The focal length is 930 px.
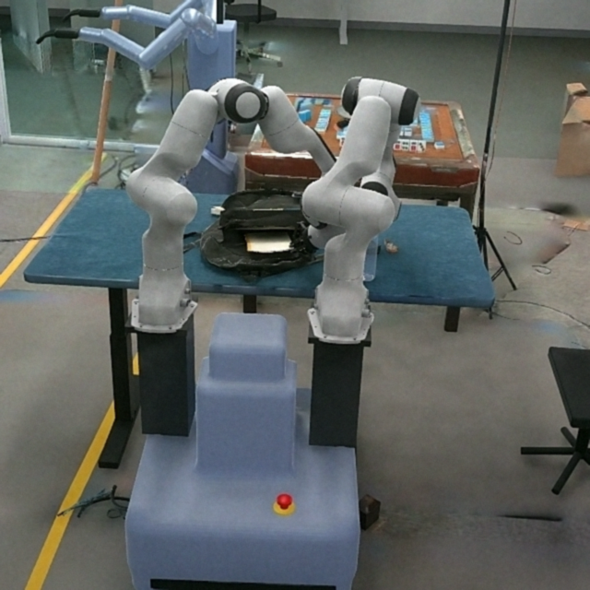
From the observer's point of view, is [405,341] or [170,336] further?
[405,341]

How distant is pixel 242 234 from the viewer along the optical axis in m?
3.105

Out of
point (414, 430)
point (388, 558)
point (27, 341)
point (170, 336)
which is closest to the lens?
point (170, 336)

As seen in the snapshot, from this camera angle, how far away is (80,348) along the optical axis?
12.858 ft

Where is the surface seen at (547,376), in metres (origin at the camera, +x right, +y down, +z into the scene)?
(1.052, 0.340, 3.860)

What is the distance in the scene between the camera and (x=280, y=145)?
2527mm

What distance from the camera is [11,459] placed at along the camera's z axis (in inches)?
128.16

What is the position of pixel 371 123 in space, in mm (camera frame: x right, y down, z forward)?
(198, -446, 2415)

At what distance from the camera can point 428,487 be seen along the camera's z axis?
3205 mm

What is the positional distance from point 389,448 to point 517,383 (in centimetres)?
73.0

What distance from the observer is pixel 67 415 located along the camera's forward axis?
3498mm

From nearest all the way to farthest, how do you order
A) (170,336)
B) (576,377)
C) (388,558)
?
(170,336) < (388,558) < (576,377)

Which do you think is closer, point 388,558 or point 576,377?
point 388,558

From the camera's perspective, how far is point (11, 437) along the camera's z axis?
3366 millimetres

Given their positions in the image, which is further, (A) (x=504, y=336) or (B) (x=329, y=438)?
(A) (x=504, y=336)

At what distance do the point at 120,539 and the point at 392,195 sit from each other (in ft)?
4.527

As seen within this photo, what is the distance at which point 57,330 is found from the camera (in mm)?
4046

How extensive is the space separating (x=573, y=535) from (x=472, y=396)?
2.654 feet

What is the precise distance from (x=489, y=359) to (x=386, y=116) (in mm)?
1802

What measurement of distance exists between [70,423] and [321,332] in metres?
1.359

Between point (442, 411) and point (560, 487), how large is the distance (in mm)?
585

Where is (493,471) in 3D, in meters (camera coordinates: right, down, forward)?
(0.707, 0.628, 3.294)

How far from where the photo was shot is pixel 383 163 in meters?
2.895
